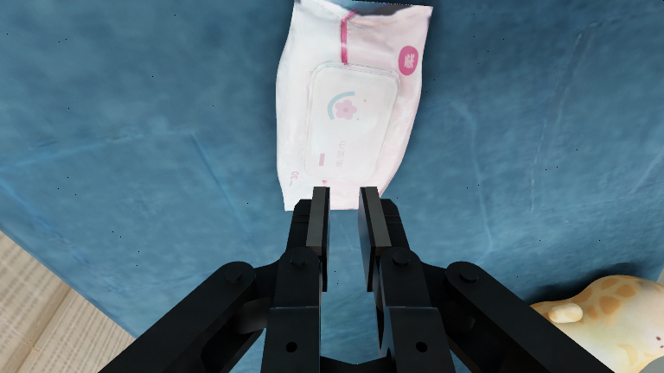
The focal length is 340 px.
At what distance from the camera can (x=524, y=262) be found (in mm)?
411

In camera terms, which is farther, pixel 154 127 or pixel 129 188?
pixel 129 188

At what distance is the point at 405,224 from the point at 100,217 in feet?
0.994

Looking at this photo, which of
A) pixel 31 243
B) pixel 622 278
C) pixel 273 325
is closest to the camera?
pixel 273 325

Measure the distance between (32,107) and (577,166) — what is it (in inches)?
18.50

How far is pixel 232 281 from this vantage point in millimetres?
94

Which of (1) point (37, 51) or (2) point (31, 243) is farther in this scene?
(2) point (31, 243)

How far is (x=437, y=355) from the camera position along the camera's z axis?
0.072 m

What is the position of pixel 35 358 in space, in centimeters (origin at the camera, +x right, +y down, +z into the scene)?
(-76.2, 44.4, 87.6)

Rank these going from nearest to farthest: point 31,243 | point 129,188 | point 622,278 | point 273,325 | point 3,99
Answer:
point 273,325 → point 3,99 → point 129,188 → point 31,243 → point 622,278

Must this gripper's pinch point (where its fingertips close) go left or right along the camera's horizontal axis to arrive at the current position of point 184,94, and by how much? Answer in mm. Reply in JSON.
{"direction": "left", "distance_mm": 118}

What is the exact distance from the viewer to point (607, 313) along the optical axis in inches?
15.11

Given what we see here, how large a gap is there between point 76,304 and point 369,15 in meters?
1.238

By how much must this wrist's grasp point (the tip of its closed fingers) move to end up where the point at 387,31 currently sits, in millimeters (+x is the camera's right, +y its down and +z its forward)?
(31, -113, 84)

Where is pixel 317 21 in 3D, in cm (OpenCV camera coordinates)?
(-0.9, -10.3, 21.3)

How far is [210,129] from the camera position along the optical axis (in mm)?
280

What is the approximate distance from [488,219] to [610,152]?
4.84 inches

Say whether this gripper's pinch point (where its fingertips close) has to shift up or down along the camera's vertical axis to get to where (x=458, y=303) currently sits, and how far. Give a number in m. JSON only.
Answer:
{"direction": "down", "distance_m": 0.021}

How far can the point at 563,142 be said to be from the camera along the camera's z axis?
0.307 m

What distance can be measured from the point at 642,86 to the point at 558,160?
0.082 m

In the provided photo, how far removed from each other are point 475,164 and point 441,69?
0.336ft

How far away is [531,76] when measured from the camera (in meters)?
0.267

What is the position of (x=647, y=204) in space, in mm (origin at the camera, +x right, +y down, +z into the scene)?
(334, 19, 361)

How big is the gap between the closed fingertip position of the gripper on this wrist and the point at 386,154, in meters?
0.141

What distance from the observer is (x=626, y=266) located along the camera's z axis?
1.400 feet

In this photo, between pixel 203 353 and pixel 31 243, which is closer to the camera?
pixel 203 353

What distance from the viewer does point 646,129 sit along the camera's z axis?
0.995ft
